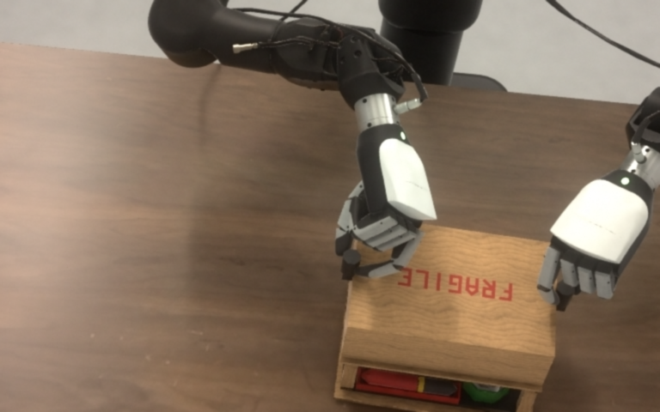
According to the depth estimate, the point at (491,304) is 1.83 m from the camera.
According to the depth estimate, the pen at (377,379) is 1.90 m from the camera.
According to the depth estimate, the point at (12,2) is 3.21 m from the camera.
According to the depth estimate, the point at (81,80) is 2.16 m from the camera.
